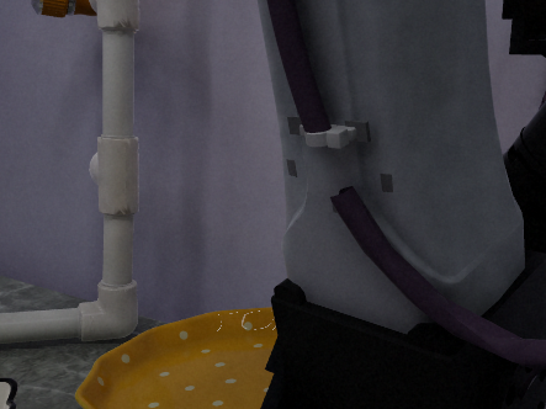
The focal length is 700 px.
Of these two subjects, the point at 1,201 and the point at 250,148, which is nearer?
the point at 250,148

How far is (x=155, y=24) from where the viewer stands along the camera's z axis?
677 mm

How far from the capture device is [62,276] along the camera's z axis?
0.788 metres

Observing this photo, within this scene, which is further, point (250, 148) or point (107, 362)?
point (250, 148)

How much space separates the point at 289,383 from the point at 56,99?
0.599 metres

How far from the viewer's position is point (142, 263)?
0.719 meters

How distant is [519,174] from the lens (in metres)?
0.345

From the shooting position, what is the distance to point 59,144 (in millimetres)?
768

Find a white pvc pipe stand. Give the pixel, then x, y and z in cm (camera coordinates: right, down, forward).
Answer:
(116,11), at (-12.3, -15.1, 55.3)

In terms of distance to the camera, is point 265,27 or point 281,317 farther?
point 281,317

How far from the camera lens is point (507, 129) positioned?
1.669 ft

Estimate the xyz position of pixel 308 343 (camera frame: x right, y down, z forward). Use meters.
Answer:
(0.012, 0.045, 0.226)

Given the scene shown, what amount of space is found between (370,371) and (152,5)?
1.785 feet

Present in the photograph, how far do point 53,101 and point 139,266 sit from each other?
0.208m

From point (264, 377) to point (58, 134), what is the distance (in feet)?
1.426

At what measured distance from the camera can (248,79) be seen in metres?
0.627

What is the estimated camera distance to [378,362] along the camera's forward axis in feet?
0.677

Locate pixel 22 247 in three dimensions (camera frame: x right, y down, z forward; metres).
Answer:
(-0.294, 0.050, 0.820)
